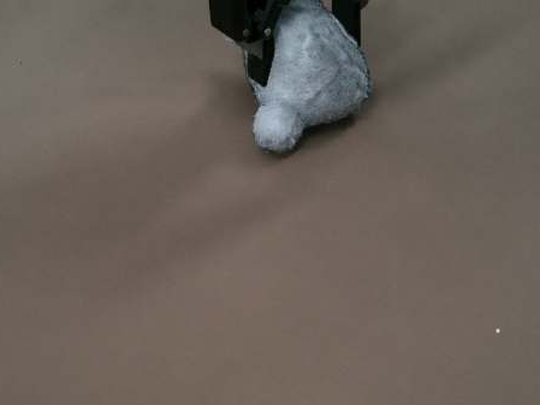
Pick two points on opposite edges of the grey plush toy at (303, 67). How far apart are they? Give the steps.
Actual size ≈ 7.6 cm
Opposite edges: (255, 97), (354, 37)
Size in pixels = √((354 − 255)² + (97 − 37)²) = 116 px
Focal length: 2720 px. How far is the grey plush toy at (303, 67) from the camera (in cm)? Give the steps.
Depth = focal length × actual size / size in pixels = 2720 × 7.6 / 116 = 178.2 cm
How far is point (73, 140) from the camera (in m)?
1.799
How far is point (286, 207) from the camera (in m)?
1.731
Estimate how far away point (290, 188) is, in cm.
174.8
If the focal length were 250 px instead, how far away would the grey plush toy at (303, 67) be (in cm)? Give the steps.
Depth = focal length × actual size / size in pixels = 250 × 7.6 / 116 = 16.4 cm
